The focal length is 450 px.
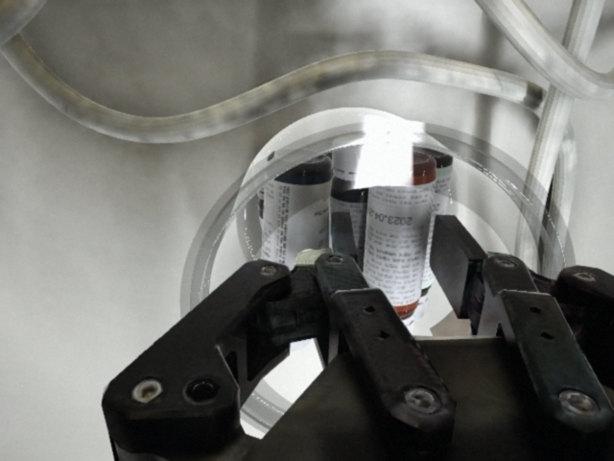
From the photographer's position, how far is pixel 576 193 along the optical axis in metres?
0.213

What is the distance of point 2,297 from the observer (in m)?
0.223

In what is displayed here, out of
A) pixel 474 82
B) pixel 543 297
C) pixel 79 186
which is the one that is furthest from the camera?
pixel 79 186

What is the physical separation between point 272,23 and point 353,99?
0.142ft

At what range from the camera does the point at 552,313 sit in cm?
9.7

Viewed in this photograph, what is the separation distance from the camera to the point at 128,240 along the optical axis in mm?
213

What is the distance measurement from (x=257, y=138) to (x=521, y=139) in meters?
0.116

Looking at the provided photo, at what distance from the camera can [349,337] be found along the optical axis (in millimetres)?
93

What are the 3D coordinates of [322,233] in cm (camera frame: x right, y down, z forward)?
(0.6, 0.1, 16.6)

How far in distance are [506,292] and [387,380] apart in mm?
44

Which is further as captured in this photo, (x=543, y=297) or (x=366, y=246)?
(x=366, y=246)

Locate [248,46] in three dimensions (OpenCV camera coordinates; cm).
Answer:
(-2.3, -7.2, 17.8)

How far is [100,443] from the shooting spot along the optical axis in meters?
0.271

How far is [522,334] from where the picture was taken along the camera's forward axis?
0.090 metres

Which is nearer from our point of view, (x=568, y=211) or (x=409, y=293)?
(x=409, y=293)

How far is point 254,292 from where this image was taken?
110 mm

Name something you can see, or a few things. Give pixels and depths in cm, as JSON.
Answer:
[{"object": "tangled cables", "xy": [557, 109], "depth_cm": 14.9}]
